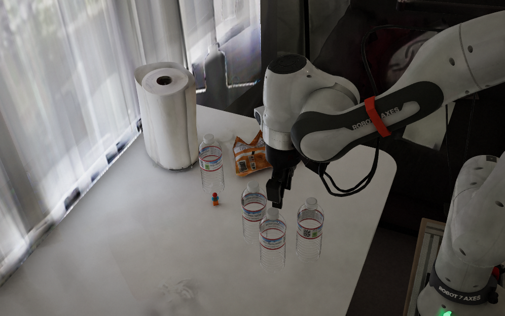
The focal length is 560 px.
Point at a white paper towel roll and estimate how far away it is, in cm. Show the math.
Position in the image: (174, 101)
Edges: (162, 62), (178, 169)
Size in pixels = √((178 - 162)² + (169 - 62)²) = 108 px
Actual size ≈ 31.3 cm
Depth = focal length · actual size / size in pixels = 560 · 31.3 / 108 = 162.3 cm
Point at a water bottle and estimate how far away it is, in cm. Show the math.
Position in the image: (310, 240)
Edges: (296, 232), (322, 233)
Size in pixels = √((322 - 296)² + (233 - 232)²) = 26 px
Actual size ≈ 6.1 cm
Depth = focal length · actual size / size in pixels = 560 · 6.1 / 26 = 131.4 cm
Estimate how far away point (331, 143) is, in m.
0.929
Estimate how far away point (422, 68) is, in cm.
86.1
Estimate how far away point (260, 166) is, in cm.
164.4
